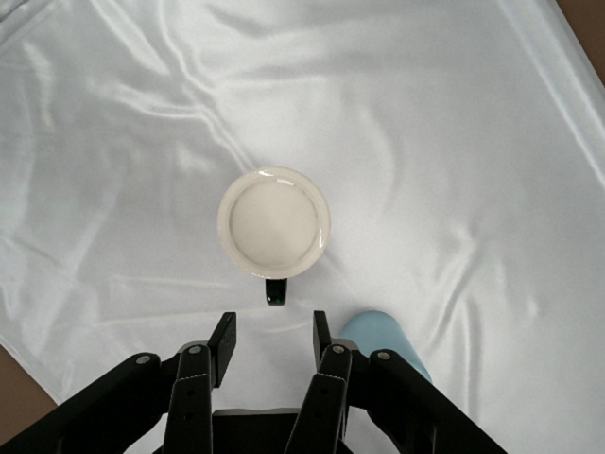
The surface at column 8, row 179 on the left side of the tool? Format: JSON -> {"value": true}
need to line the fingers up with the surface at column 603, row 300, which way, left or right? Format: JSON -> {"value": "right"}
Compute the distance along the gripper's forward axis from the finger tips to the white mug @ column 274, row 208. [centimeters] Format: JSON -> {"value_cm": 4.2}
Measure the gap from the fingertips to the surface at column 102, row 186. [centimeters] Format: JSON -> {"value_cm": 25.0}
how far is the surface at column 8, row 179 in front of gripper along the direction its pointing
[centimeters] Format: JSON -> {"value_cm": 13.0}
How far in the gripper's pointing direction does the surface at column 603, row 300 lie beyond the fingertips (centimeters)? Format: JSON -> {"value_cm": 12.5}
